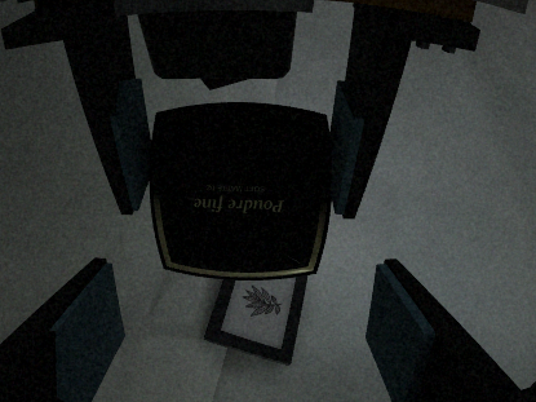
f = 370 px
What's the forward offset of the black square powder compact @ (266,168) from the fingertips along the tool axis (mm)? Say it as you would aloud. twenty-seven millimetres
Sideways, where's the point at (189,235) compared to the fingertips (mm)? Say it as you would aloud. left: twenty-two millimetres
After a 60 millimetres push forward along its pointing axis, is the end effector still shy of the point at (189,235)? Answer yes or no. no
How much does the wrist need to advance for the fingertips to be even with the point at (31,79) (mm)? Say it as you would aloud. seventy-one millimetres
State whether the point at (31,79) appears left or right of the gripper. left
